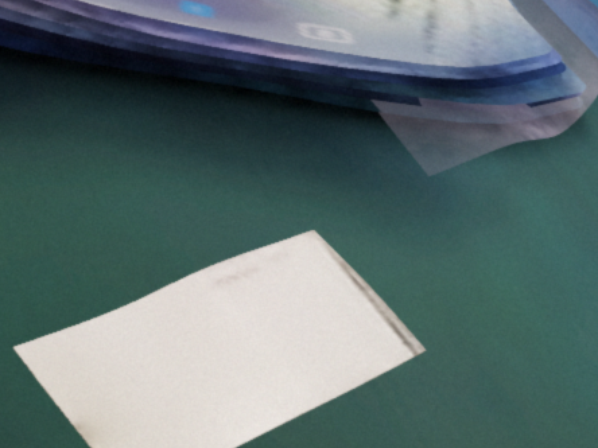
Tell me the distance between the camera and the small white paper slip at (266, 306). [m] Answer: 0.318 m
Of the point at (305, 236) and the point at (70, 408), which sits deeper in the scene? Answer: the point at (305, 236)
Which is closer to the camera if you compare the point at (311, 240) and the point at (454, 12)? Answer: the point at (311, 240)
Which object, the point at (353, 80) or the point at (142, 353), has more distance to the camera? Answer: the point at (353, 80)
